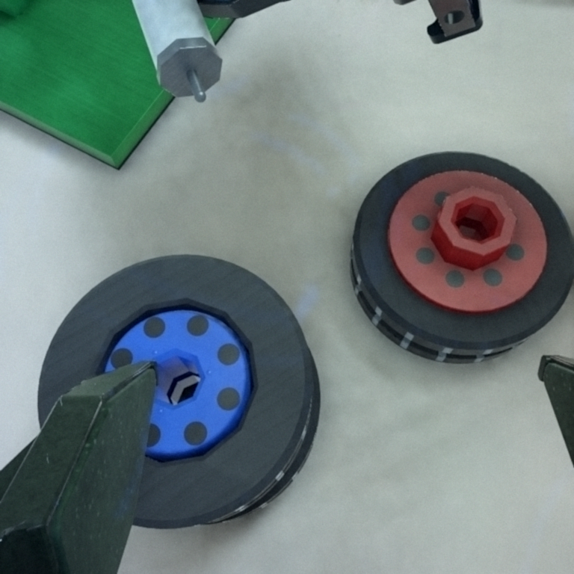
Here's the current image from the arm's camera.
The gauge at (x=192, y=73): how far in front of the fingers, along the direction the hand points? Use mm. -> 61 millimetres
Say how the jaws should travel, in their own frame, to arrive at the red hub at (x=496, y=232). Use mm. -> right: 50 millimetres / up: 7 millimetres / forward: 60 millimetres
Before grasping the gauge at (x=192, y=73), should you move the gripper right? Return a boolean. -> false
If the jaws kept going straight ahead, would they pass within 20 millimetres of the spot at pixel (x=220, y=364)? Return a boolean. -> false
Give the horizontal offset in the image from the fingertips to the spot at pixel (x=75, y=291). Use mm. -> left: 90 millimetres
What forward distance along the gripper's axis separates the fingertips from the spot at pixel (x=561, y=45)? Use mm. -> 161 millimetres
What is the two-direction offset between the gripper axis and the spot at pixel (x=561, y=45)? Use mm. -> right: 104 millimetres / up: 52 millimetres
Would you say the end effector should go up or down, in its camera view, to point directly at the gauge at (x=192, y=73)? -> up
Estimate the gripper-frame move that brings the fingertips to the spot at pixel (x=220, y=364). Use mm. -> left: 30 millimetres / down: 15 millimetres / forward: 24 millimetres
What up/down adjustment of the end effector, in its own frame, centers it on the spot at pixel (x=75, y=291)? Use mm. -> down: 26 millimetres
